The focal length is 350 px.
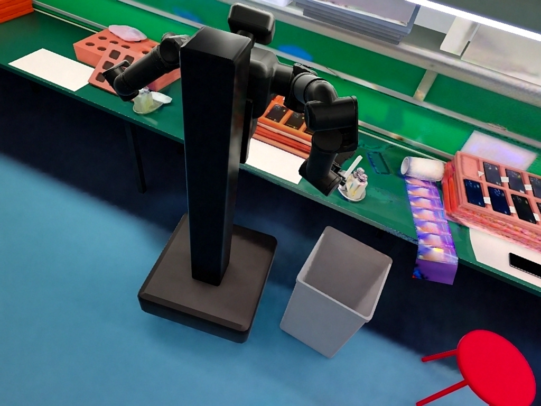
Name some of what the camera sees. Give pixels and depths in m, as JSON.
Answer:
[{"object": "red stool", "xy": [475, 351], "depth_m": 1.488}, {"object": "grey container", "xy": [337, 267], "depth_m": 1.859}]

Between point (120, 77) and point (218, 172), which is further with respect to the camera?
point (120, 77)

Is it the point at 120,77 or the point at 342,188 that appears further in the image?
the point at 342,188

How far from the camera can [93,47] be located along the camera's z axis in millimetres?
1929

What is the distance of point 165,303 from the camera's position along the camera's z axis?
1642 millimetres

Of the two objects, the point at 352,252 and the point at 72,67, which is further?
the point at 72,67

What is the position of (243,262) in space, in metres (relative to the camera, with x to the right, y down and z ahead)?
(-0.145, 0.316, 1.839)

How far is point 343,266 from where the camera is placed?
1829 mm

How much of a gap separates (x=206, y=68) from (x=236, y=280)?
115.6 cm

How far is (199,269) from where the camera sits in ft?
5.405

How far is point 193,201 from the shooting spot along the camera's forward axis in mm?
1282

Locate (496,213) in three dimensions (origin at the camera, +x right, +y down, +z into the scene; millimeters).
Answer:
(969, 44, 1479)

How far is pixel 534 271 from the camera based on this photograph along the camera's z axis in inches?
56.66

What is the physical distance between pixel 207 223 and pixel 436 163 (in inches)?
44.71

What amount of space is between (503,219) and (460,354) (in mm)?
604

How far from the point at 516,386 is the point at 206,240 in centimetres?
140.8

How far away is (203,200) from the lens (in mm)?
1261

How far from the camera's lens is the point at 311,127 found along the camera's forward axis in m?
0.886
